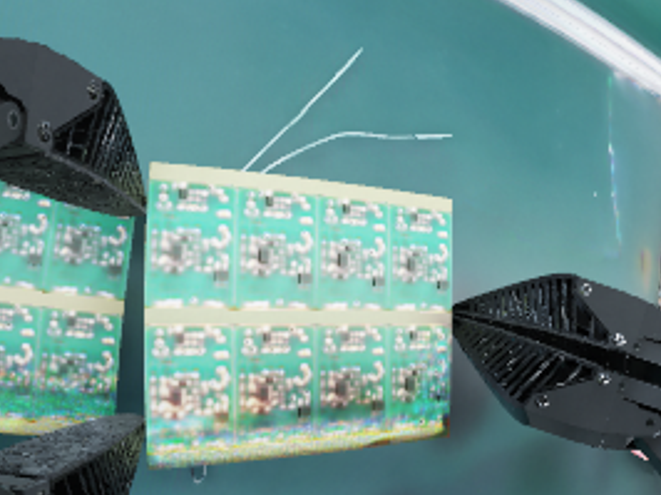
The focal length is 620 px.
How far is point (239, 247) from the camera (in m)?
0.199
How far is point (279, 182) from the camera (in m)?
0.206
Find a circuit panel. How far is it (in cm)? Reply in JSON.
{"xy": [242, 287], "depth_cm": 19.9}
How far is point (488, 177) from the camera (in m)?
0.365
